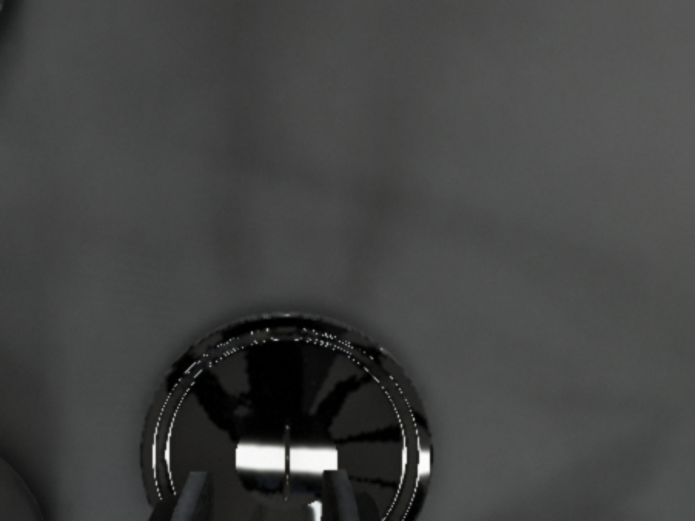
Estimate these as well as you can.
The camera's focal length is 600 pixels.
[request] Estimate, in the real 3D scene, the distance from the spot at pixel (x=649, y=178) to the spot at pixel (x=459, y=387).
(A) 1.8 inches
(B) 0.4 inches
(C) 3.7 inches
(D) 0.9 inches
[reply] C
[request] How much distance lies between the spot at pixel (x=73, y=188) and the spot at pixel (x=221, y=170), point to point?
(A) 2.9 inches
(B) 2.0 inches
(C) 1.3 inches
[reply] B
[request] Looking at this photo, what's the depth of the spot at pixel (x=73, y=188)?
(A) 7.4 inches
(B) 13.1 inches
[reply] A
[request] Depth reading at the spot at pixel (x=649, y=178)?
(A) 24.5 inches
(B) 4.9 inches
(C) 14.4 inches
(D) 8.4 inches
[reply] D
